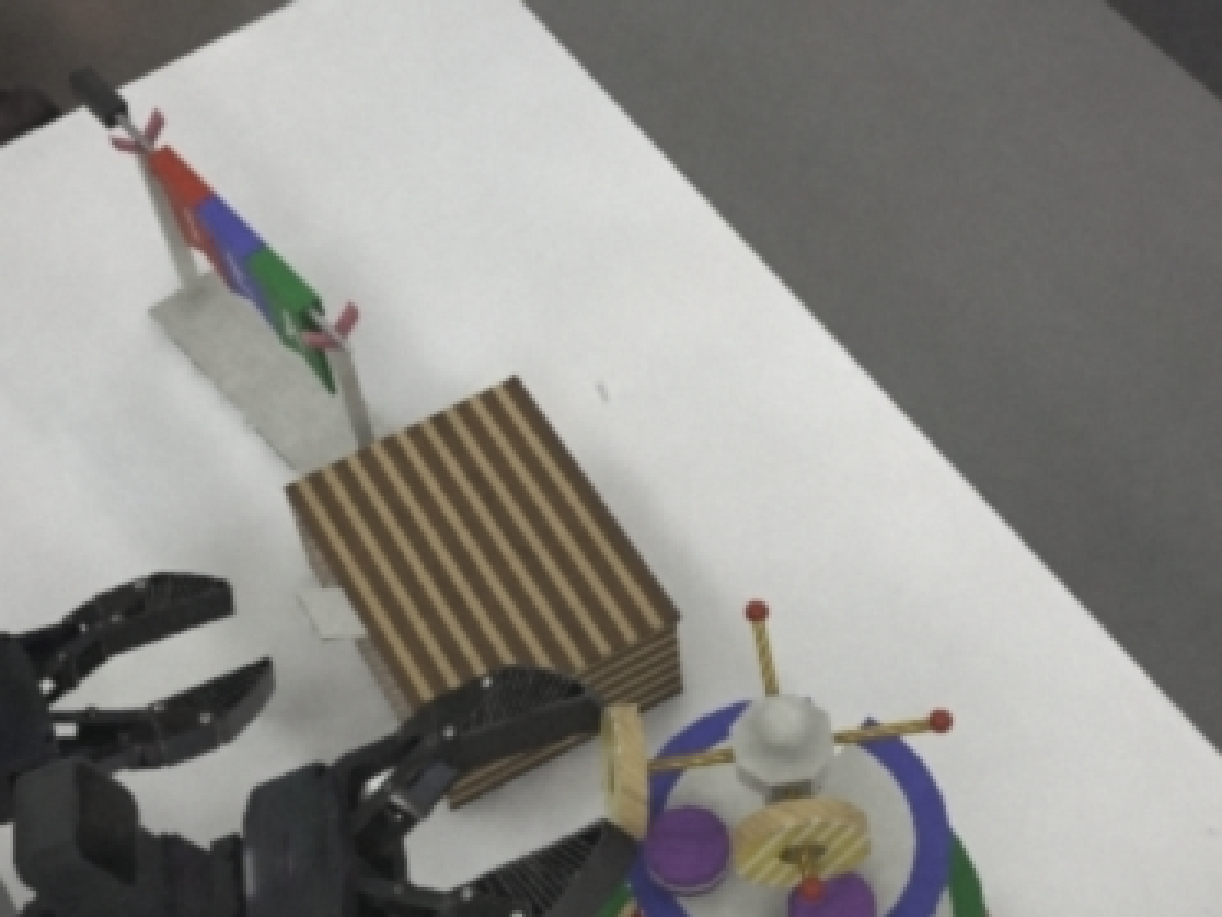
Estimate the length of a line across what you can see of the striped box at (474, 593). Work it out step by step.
Real size ≈ 16.0 cm
Edges: (361, 650), (617, 522)
Apparent size = √((617 − 361)² + (650 − 522)²) = 286 px
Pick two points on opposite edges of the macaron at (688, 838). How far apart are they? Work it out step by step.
Real size ≈ 3.9 cm
Edges: (688, 806), (688, 897)
Apparent size = 897 − 806 = 91 px
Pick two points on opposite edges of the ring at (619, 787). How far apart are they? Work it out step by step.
Real size ≈ 5.0 cm
Edges: (618, 707), (629, 834)
Apparent size = √((629 − 618)² + (834 − 707)²) = 127 px
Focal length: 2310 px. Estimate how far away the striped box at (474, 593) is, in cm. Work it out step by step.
Distance from the camera = focal length × real size ÷ apparent size = 2310 × 16.0 ÷ 286 = 129.2 cm
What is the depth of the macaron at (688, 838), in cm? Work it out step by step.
Distance from the camera = focal length × real size ÷ apparent size = 2310 × 3.9 ÷ 91 = 99.0 cm
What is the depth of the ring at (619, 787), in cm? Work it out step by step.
Distance from the camera = focal length × real size ÷ apparent size = 2310 × 5.0 ÷ 127 = 90.9 cm
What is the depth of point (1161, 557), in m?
2.228
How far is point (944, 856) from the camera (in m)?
0.984
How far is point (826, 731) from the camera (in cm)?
92.1
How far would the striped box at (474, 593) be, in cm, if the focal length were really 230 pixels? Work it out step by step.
Distance from the camera = focal length × real size ÷ apparent size = 230 × 16.0 ÷ 286 = 12.9 cm
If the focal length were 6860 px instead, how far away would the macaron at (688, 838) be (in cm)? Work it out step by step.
Distance from the camera = focal length × real size ÷ apparent size = 6860 × 3.9 ÷ 91 = 294.0 cm
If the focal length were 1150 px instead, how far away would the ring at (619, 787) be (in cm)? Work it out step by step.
Distance from the camera = focal length × real size ÷ apparent size = 1150 × 5.0 ÷ 127 = 45.3 cm
